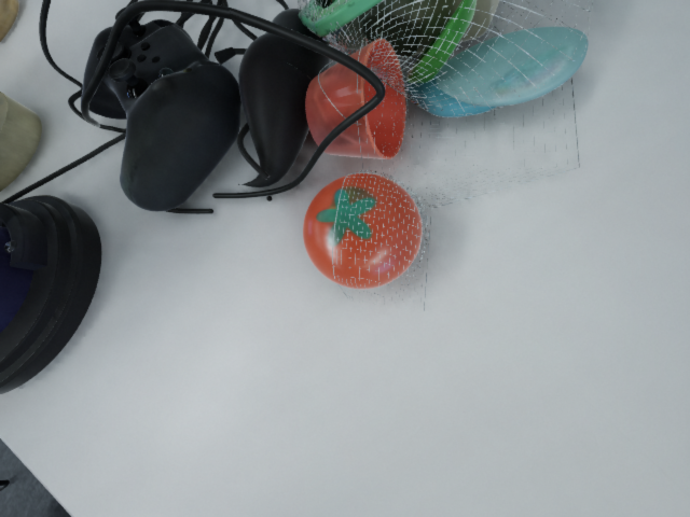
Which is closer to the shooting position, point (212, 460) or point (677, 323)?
point (677, 323)

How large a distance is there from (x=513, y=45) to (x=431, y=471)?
0.733 ft

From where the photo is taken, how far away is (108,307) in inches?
7.15

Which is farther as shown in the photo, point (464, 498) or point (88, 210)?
point (88, 210)

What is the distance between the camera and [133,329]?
0.565ft

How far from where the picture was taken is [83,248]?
0.600 feet

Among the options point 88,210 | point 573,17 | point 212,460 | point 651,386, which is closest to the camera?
point 651,386

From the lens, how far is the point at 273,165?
16.3cm

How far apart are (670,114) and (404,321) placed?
7.43 inches

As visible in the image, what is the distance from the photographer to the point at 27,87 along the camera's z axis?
292mm

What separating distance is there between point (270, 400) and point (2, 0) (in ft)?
2.137

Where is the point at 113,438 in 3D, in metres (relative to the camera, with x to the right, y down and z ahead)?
(-0.145, 0.113, 0.154)

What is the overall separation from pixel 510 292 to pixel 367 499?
126 mm

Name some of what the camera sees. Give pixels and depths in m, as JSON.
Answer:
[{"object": "thin black cable", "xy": [44, 8], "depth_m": 0.201}]

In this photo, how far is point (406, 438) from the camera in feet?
0.402

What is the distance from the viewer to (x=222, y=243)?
0.176m

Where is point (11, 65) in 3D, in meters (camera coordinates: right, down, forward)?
(-0.429, -0.249, 0.316)

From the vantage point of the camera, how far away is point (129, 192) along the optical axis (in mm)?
160
